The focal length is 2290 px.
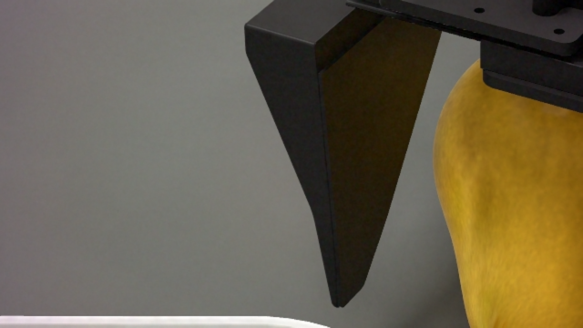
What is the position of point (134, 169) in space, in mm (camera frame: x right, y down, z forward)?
(-47, 2, 684)

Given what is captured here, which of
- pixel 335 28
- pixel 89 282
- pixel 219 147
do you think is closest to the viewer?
pixel 335 28

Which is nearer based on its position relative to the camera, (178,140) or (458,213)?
(458,213)

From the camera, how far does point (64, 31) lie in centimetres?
75.2

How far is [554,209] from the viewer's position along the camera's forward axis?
1.849 feet

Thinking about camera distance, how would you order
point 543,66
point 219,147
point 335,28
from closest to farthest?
1. point 543,66
2. point 335,28
3. point 219,147

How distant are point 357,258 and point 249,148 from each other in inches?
4.23

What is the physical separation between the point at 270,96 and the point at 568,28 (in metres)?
0.085

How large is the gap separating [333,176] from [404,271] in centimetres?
7.3

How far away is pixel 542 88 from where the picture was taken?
1.693ft

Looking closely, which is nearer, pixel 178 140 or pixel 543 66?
pixel 543 66

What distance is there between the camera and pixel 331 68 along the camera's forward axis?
0.553 metres

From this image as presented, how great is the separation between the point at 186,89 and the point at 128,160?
0.127 ft

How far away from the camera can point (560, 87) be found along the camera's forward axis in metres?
0.514

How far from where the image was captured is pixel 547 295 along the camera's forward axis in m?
0.565

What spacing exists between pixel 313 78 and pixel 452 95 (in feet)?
0.183

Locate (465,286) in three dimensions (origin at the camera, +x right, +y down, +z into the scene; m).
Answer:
(0.044, 0.031, 0.581)

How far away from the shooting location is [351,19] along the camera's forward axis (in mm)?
558

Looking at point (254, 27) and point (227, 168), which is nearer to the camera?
point (254, 27)

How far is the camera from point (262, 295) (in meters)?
0.629

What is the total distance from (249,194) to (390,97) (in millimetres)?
96

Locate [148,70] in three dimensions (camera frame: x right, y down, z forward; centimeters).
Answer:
(-4.5, -3.0, 72.7)

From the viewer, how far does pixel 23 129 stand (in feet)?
2.323
